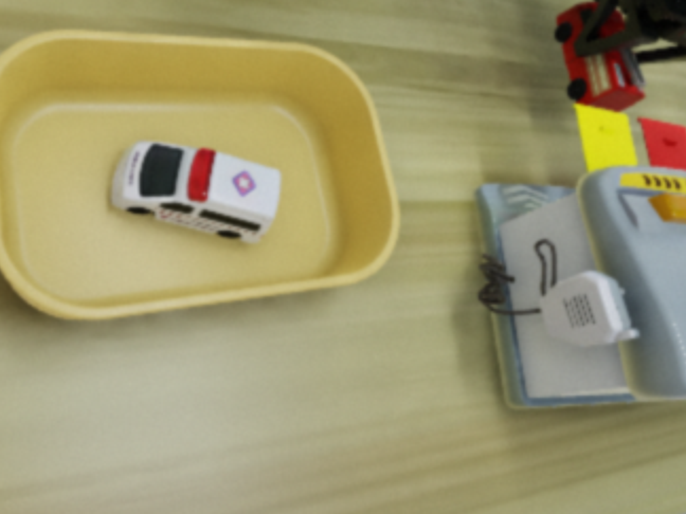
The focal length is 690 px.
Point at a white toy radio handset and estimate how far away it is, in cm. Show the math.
Pixel: (574, 307)
Edge pixels: (546, 326), (624, 300)
Size in the image = sqrt((624 - 546)**2 + (326 - 300)**2) = 82 px
True size ~ 5.2 cm
Distance from the camera = focal length * true size / size in the image = 690 * 5.2 / 82 = 43.8 cm
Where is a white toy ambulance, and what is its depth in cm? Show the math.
Pixel: (191, 182)
Edge pixels: (116, 166), (277, 209)
Size in the image = sqrt((277 - 116)**2 + (209 - 166)**2) = 167 px
True size ~ 10.1 cm
Distance from the camera = focal length * true size / size in the image = 690 * 10.1 / 167 = 41.7 cm
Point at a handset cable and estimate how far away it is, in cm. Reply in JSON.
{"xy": [494, 282], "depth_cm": 49.2}
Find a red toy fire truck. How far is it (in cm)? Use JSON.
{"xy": [615, 89], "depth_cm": 55.0}
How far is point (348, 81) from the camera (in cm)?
46.9
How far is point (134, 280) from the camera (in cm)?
41.5
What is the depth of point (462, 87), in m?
0.602
